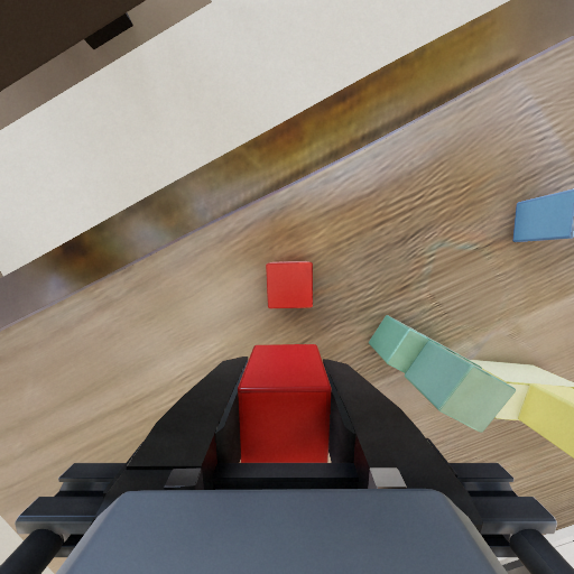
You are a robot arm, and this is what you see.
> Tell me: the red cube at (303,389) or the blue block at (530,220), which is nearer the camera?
the red cube
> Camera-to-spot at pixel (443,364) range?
102 mm
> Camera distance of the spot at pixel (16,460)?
168 mm
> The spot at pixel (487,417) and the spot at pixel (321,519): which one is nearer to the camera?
the spot at pixel (321,519)
